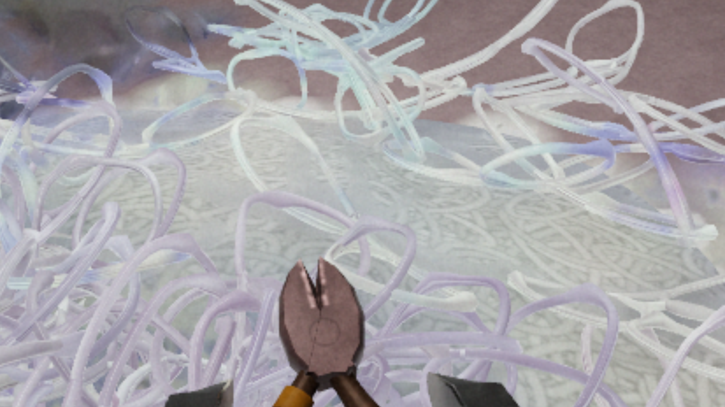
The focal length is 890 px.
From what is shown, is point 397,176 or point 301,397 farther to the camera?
point 397,176

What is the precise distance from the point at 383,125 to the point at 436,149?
4.03 inches

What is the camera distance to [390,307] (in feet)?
1.19

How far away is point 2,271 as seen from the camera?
0.26m

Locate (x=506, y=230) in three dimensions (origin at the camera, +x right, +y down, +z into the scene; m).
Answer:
(0.069, 0.013, 0.431)

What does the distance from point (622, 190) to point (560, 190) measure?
0.266ft

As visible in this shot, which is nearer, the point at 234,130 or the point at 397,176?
the point at 234,130

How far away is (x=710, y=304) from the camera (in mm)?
414

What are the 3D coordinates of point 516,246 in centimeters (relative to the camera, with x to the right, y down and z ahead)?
(7.2, 2.0, 42.1)

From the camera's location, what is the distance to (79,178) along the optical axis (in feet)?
1.34

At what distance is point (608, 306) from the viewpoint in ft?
0.96

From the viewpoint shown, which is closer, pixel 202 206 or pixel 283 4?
pixel 202 206

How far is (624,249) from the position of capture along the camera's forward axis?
44.0 centimetres

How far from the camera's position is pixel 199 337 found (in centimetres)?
27.6

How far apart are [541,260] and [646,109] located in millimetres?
110

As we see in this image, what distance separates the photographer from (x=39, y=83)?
0.62m

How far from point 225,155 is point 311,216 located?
0.12 m

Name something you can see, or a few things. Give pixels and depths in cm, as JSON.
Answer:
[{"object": "black handled pliers", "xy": [313, 330], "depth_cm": 23.9}]
